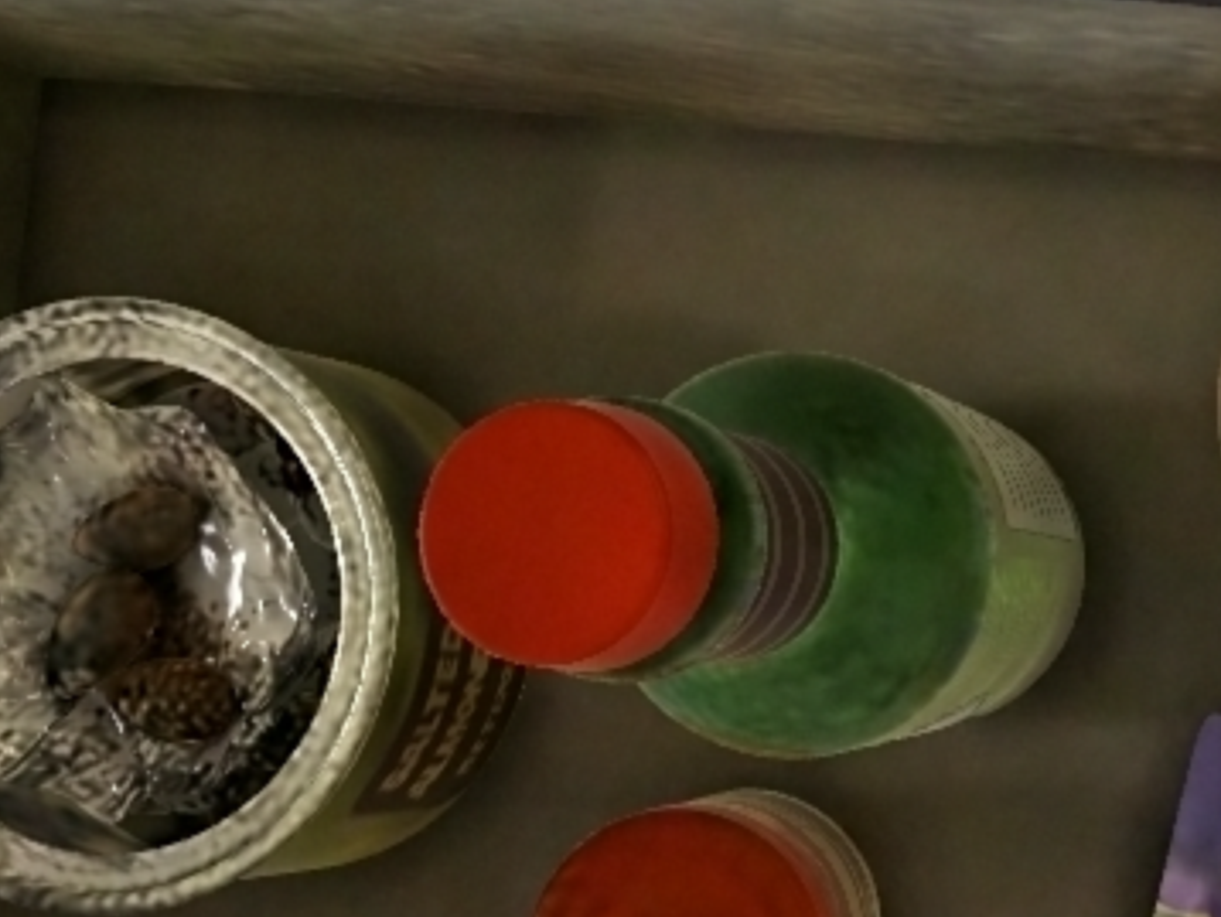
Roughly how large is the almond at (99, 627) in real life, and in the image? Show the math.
True span ≈ 2.1 cm
Edge pixels: (44, 683), (146, 581)
Span in the image = √((146 − 44)² + (683 − 581)²) = 144 px
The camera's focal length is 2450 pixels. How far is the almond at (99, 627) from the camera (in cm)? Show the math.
Distance = focal length × true span / span in the image = 2450 × 2.1 / 144 = 35.7 cm
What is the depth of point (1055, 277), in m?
0.383
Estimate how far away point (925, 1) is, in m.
0.305
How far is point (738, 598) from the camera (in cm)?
22.7
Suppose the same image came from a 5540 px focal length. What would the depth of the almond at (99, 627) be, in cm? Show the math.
Distance = focal length × true span / span in the image = 5540 × 2.1 / 144 = 80.8 cm
